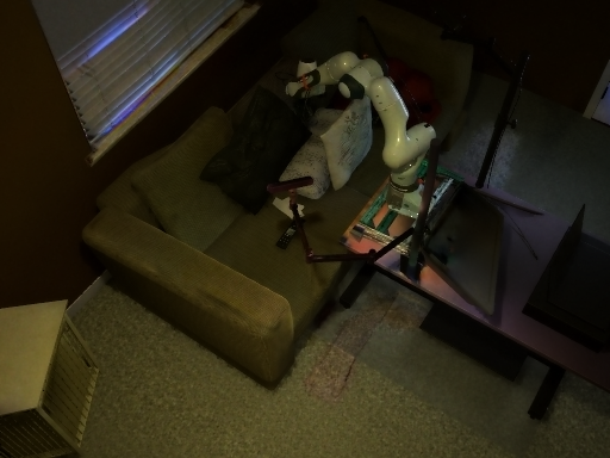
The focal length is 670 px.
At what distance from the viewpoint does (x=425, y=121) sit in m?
3.63

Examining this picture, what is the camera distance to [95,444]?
122.27 inches

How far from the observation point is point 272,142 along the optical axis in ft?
10.10

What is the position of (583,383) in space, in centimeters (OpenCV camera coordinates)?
(135.4, 75.1, 325.7)

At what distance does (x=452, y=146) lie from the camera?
4.02 meters

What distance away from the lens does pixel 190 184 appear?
304.2 cm

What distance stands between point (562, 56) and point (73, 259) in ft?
9.92

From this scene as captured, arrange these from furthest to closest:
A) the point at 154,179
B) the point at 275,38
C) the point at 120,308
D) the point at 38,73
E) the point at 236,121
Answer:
the point at 275,38 → the point at 120,308 → the point at 236,121 → the point at 154,179 → the point at 38,73

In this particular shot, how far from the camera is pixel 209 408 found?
319.8cm

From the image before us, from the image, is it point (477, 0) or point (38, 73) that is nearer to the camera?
point (38, 73)

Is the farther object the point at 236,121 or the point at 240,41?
the point at 240,41

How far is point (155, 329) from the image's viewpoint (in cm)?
343.2

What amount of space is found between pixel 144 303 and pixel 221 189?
765 millimetres

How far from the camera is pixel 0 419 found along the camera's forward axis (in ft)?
8.40

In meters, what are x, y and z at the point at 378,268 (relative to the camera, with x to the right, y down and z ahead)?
(0.381, 0.208, 3.480)

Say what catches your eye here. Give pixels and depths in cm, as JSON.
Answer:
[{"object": "dark pillow", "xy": [253, 143], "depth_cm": 302.9}, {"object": "white pillow", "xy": [353, 135], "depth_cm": 323.8}, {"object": "tv remote", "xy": [293, 228], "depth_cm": 326.8}]

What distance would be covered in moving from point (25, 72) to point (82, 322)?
4.790 ft

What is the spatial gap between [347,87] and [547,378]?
1.68 metres
